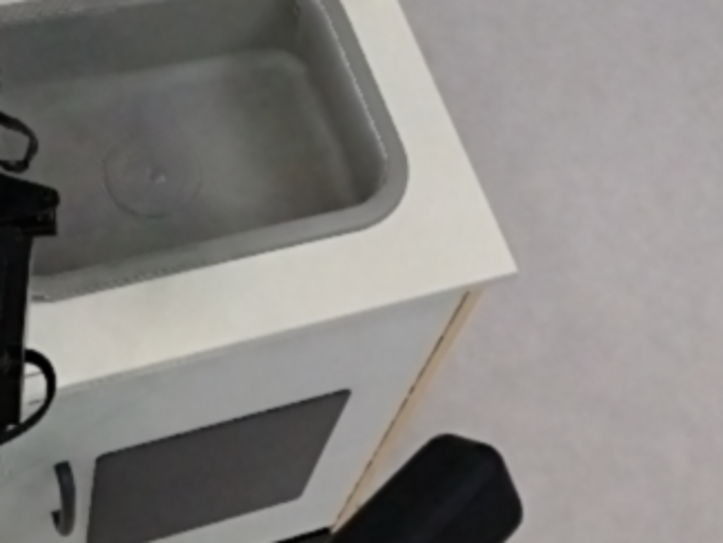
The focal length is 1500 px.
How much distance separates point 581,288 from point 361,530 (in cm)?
129.3

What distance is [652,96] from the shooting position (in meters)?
1.77

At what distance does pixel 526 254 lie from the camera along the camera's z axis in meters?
1.64

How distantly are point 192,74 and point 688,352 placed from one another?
0.87 meters

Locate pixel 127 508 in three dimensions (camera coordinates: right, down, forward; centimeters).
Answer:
(-15.0, 15.3, 96.2)

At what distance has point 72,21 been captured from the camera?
84.3cm

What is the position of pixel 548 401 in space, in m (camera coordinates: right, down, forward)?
(0.195, 0.135, 1.558)

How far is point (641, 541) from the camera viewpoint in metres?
1.51

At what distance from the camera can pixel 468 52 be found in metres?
1.75

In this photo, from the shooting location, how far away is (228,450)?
930 millimetres

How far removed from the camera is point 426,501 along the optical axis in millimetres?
362

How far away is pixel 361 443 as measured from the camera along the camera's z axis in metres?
1.03

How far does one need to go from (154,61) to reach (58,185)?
3.89 inches

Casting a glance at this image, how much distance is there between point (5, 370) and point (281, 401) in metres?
0.56

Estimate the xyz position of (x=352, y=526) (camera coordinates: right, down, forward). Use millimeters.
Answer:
(-2, 62, 364)

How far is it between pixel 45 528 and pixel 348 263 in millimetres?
294

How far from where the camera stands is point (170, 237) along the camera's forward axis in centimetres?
86.1
